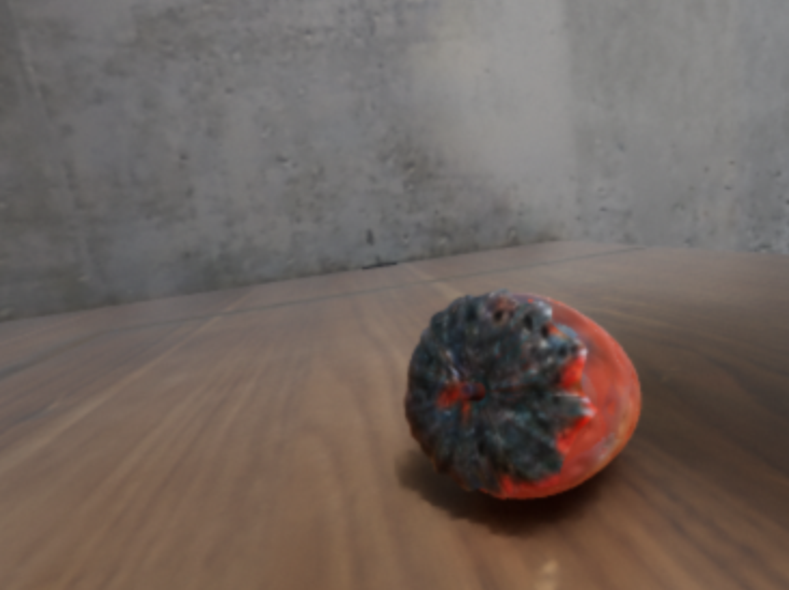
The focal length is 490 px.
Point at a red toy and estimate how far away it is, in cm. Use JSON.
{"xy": [524, 390], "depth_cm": 7.6}
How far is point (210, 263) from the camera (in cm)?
59.2
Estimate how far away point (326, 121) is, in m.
0.585
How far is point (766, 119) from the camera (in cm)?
70.3
